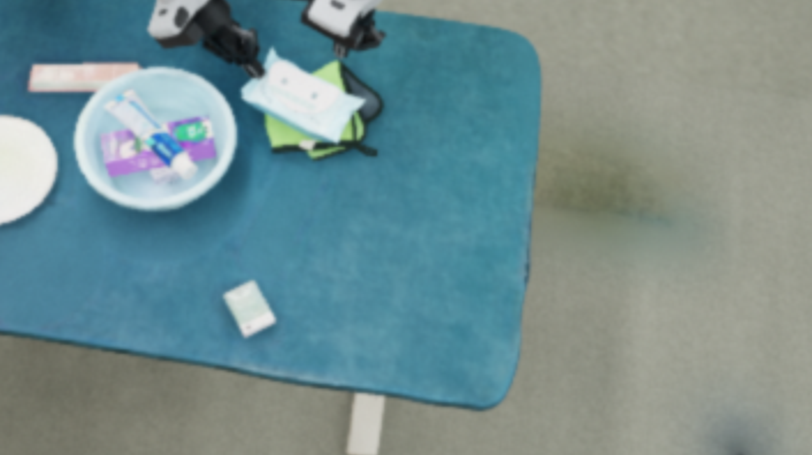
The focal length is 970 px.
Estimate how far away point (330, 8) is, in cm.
137.0
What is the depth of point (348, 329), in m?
1.516
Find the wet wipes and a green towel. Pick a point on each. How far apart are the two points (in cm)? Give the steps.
Wet wipes: pixel (320, 106), depth ≈ 159.2 cm
Green towel: pixel (339, 72), depth ≈ 167.4 cm
Difference in the image plane ≈ 8.0 cm
Depth difference = 167.4 − 159.2 = 8.2 cm
Distance = √(difference in the image plane² + depth difference²) = √(8.0² + 8.2²) = 11.5 cm
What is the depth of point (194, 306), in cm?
153.3
